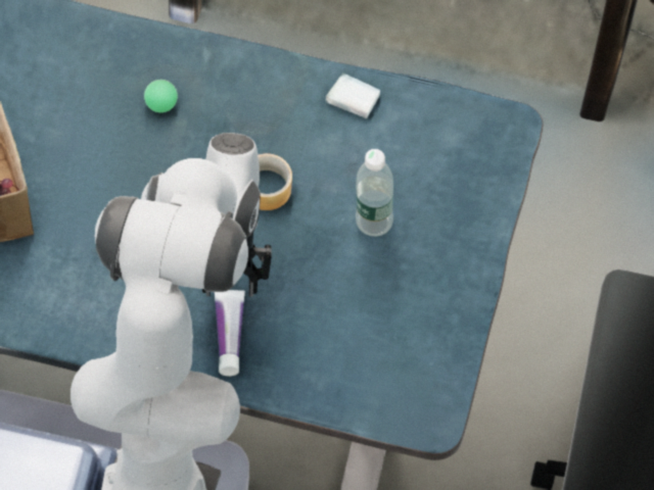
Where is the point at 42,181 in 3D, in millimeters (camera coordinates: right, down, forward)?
(-501, -112, 4144)

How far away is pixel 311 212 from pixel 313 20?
1.182 metres

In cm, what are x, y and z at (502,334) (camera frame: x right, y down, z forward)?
(36.3, 18.5, 487.5)

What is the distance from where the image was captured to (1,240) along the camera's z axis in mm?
4076

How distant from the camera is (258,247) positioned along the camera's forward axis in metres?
4.099

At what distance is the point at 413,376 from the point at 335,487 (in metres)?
0.760

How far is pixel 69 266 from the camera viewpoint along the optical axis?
4.064 metres

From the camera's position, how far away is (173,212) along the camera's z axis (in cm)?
331.8

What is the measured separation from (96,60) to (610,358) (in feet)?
3.574

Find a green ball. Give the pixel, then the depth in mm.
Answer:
[157, 98], 4177 mm

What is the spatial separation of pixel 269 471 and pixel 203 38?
92.8cm

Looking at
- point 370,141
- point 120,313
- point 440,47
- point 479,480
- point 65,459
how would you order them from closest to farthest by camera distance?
point 120,313 → point 65,459 → point 370,141 → point 479,480 → point 440,47

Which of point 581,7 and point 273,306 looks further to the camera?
point 581,7

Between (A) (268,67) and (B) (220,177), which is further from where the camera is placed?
(A) (268,67)

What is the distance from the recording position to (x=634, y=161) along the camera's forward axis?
5.092 metres

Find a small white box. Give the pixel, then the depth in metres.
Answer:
(348, 97), 4.233 metres

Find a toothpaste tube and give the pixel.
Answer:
[228, 324]

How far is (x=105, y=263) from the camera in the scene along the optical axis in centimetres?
333.7

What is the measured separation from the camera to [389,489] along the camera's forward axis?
469.6 cm

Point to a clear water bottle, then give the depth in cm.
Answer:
(373,206), 402.4 cm

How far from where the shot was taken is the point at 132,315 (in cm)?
331.4
